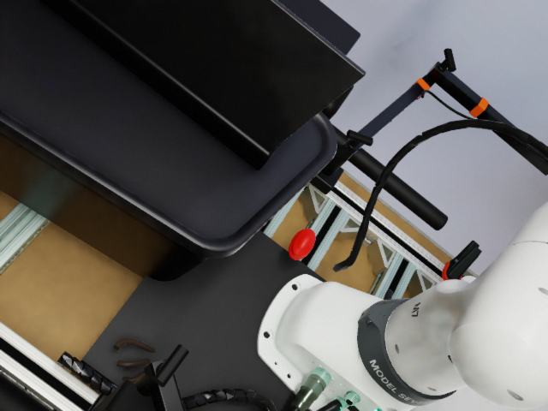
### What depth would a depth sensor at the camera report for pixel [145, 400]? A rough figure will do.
about 0.67 metres

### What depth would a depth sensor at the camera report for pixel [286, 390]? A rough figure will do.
about 0.89 metres

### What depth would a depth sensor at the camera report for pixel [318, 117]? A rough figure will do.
about 0.87 metres

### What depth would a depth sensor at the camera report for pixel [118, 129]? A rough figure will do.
about 0.76 metres

